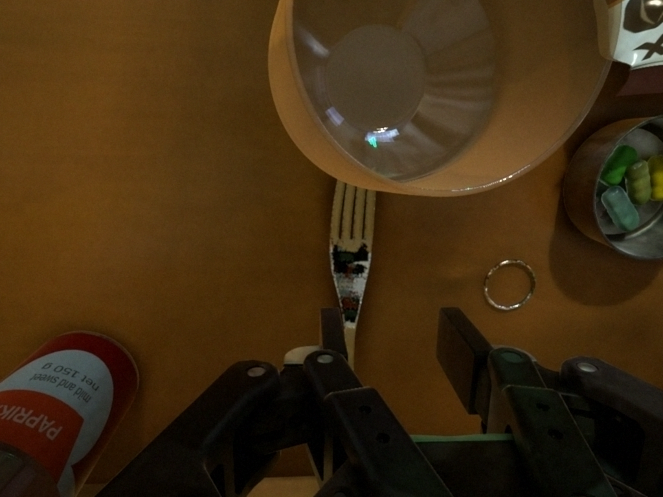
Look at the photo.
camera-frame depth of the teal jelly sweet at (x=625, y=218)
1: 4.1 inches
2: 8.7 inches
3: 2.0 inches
2
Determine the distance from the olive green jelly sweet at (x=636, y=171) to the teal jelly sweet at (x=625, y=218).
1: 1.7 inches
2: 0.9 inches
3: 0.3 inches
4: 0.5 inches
2
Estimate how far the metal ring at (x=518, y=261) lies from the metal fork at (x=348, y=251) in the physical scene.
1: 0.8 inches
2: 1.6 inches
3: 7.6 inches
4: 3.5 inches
4
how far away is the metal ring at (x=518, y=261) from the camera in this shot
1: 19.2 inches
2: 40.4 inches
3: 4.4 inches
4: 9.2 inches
4
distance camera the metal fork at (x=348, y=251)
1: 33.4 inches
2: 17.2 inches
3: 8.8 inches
3
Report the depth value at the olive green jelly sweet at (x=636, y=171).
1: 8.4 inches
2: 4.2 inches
1
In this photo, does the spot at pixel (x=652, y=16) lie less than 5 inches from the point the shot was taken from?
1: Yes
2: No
2
